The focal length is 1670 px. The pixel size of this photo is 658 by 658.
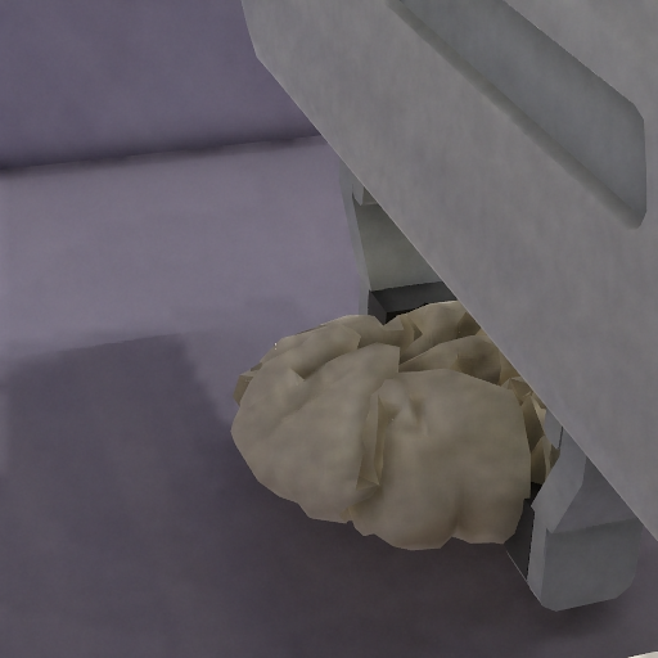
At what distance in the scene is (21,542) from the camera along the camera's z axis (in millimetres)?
319

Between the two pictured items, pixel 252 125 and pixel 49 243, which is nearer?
pixel 49 243

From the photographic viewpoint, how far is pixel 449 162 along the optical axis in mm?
263

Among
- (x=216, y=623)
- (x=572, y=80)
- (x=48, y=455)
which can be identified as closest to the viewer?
(x=572, y=80)

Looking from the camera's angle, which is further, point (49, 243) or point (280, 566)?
point (49, 243)

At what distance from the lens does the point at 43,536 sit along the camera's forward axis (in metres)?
0.321

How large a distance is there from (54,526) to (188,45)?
18.2 cm

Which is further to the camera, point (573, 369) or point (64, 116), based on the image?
point (64, 116)

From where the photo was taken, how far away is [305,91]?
0.324m

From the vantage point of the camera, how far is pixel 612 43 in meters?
0.208

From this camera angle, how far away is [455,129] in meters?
0.259

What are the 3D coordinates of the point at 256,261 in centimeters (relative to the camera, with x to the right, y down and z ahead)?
(-1.8, -1.7, 42.1)

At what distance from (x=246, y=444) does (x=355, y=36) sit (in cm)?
7.5

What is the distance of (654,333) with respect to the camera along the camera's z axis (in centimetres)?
20.8

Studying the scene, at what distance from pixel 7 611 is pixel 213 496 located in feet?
0.166

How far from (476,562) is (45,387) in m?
0.107

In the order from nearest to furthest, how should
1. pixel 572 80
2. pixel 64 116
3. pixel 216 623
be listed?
pixel 572 80 < pixel 216 623 < pixel 64 116

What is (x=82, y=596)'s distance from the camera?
0.306 meters

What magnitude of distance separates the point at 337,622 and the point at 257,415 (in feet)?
0.135

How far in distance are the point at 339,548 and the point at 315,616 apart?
2.1 centimetres

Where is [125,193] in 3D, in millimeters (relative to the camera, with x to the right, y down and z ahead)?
(-55, -37, 452)

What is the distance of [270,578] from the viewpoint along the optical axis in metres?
0.312

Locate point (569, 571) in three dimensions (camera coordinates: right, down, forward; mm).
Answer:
(40, 40, 275)
